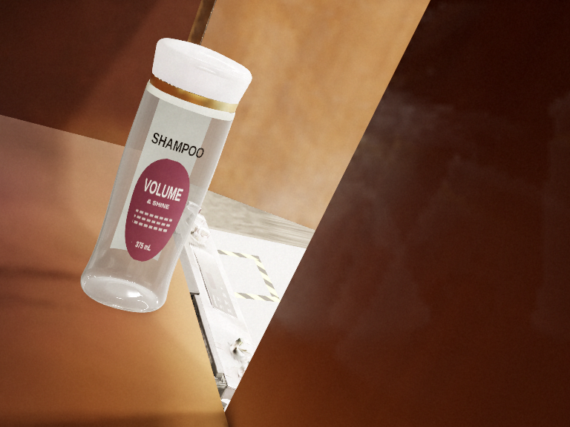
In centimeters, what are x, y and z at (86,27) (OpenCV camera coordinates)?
(-23.3, -21.9, 66.7)

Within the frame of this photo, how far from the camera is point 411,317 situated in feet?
0.866

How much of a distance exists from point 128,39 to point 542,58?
564 mm

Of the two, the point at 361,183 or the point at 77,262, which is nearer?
the point at 361,183

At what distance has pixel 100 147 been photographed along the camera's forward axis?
0.720m

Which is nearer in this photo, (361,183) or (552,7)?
(552,7)

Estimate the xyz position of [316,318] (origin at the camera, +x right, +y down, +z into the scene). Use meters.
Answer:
(0.018, 0.061, 0.332)

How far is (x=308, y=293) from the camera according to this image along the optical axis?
1.133 ft

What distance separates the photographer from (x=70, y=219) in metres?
0.545

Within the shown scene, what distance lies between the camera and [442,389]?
0.785ft

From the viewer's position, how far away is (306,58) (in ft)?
2.374

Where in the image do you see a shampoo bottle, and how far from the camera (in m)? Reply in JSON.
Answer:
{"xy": [145, 207], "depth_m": 0.419}

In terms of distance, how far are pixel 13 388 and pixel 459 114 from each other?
304mm

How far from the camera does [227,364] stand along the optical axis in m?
1.166

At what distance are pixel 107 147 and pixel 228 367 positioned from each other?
59.7 cm

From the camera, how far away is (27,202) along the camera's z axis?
0.541m

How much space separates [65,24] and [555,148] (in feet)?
1.967

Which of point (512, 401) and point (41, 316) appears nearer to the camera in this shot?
point (512, 401)
